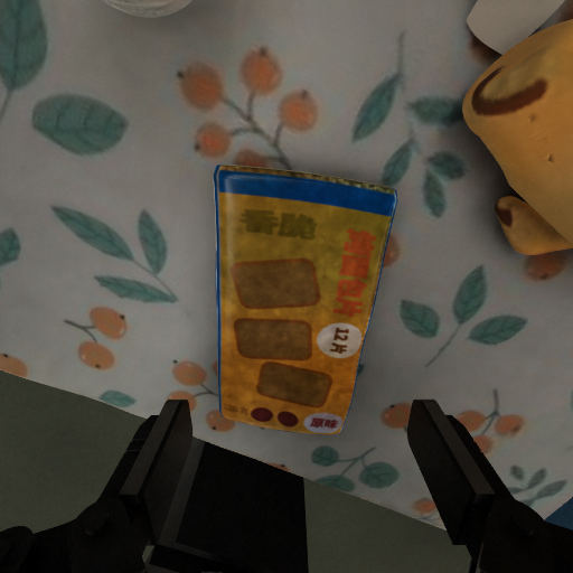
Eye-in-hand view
the surface at (x=206, y=456) vs the surface at (x=279, y=309) farther:
surface at (x=206, y=456)
the surface at (x=100, y=205) range from camera (inches):
6.4
nearer the camera, the surface at (x=467, y=225) or the surface at (x=438, y=415):
surface at (x=438, y=415)
